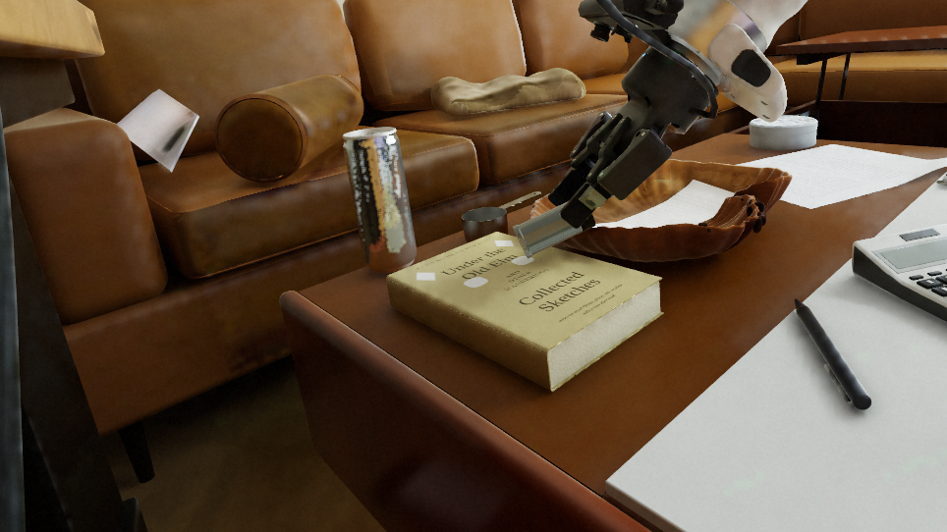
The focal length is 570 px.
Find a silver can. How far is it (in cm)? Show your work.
Location: (369, 179)
Endpoints: (368, 128), (392, 271)
Span in the image = sqrt((392 - 368)**2 + (271 - 128)**2) = 145 px
True span ~ 15.4 cm
Distance from the camera = focal length * true span / span in the image = 570 * 15.4 / 145 = 60.5 cm
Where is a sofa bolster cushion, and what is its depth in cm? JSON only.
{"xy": [290, 137], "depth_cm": 98.5}
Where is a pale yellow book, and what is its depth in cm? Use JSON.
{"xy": [550, 313], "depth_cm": 42.2}
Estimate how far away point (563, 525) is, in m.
0.291
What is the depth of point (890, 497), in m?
0.268
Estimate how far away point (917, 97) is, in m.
1.743
